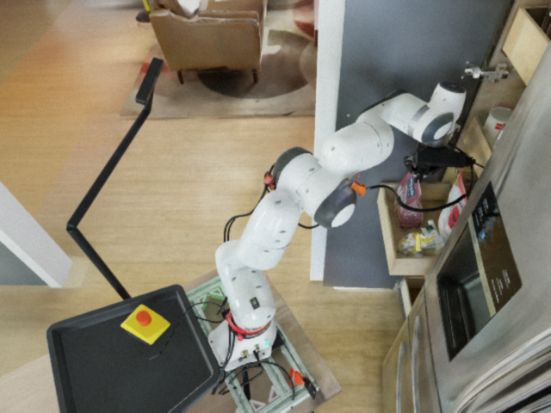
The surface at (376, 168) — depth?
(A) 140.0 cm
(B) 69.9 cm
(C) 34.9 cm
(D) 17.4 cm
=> (A) 140.0 cm
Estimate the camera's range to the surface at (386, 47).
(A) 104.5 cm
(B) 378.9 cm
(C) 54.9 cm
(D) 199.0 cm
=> (A) 104.5 cm
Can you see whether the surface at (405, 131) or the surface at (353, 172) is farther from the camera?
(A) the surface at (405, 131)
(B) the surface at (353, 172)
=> (A) the surface at (405, 131)
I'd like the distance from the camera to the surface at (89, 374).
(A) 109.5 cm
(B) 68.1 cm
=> (A) 109.5 cm
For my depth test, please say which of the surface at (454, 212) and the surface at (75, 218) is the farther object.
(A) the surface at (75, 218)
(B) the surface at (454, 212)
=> (B) the surface at (454, 212)
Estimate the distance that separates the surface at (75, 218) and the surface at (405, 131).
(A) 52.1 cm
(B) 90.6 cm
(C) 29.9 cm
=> (B) 90.6 cm
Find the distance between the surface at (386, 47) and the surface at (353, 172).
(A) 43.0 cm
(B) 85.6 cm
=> (A) 43.0 cm
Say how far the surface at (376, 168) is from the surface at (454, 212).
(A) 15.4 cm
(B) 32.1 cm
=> (B) 32.1 cm
